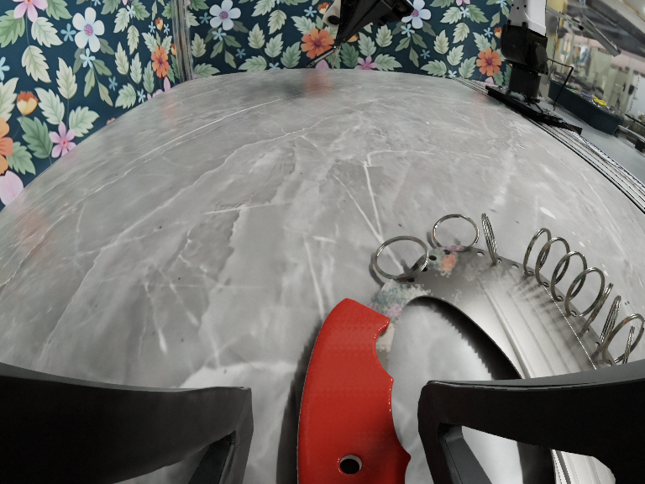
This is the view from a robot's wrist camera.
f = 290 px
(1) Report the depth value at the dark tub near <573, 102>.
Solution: Roughly 21.6 inches.
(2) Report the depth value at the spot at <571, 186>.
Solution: Roughly 8.0 inches.
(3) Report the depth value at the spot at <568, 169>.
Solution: Roughly 9.3 inches.
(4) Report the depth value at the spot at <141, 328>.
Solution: Roughly 3.9 inches.
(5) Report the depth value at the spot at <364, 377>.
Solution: Roughly 3.1 inches.
